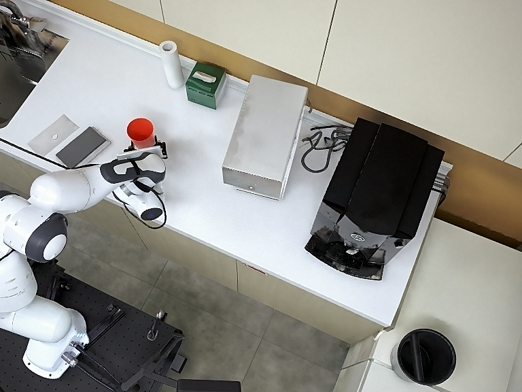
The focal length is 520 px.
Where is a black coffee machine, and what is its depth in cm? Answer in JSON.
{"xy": [362, 202], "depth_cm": 147.9}
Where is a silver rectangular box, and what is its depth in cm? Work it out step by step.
Pixel: (246, 155)
Edges: (249, 192), (279, 80)
Apparent size = sqrt((279 - 249)**2 + (192 - 80)**2) = 116 px
Actual size ~ 34.9 cm
Depth = focal length * actual size / apparent size = 520 * 34.9 / 116 = 156.4 cm
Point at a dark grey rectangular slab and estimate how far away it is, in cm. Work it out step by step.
Pixel: (81, 154)
Edges: (74, 138), (92, 160)
Apparent size = sqrt((92 - 74)**2 + (160 - 138)**2) = 28 px
Actual size ~ 10.3 cm
Depth = focal length * actual size / apparent size = 520 * 10.3 / 28 = 191.3 cm
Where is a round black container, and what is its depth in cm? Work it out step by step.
Pixel: (433, 358)
Edges: (407, 376), (446, 337)
Apparent size = sqrt((446 - 407)**2 + (376 - 337)**2) = 55 px
Actual size ~ 17.4 cm
Depth = focal length * actual size / apparent size = 520 * 17.4 / 55 = 164.5 cm
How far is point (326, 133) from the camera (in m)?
1.95
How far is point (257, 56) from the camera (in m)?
1.24
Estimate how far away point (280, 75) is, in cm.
184.7
